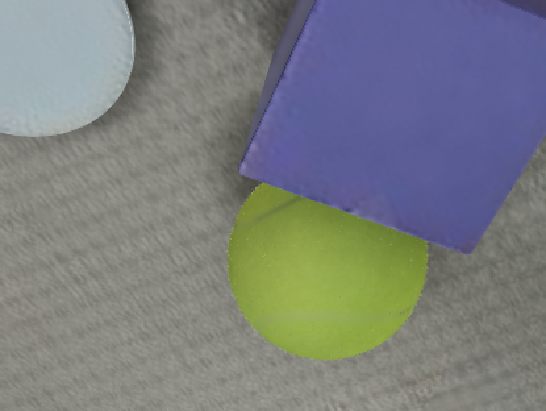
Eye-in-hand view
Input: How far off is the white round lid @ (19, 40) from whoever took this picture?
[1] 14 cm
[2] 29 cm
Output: [2]
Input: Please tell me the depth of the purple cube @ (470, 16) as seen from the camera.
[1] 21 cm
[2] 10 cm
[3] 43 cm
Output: [1]
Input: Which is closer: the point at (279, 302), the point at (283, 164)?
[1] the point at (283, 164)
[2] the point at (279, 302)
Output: [1]
